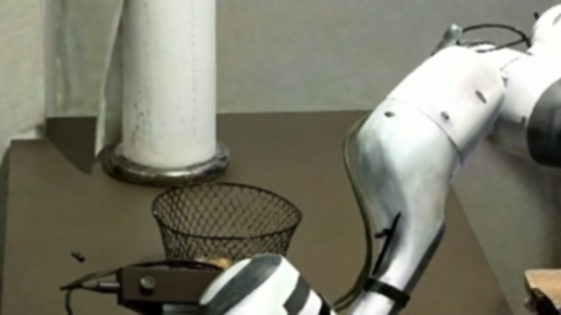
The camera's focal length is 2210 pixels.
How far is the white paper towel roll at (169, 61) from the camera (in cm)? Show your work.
Physical span: about 15.8 cm
Edges: (105, 61), (215, 61)
Apparent span = 215 - 105 = 110 px
Distance = focal length * physical span / apparent span = 2210 * 15.8 / 110 = 317.4 cm
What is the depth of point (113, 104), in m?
3.260
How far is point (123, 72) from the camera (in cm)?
325.5
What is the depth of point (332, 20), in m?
4.062
